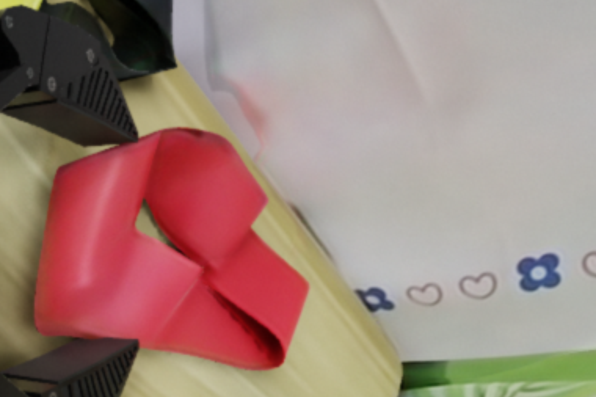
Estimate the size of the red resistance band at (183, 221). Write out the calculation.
True span ≈ 11.0 cm
Edges: (161, 351), (199, 130)
Span in the image = sqrt((199 - 161)^2 + (351 - 130)^2) = 224 px
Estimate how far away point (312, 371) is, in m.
0.316
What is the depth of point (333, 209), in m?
0.320
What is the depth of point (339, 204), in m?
0.314
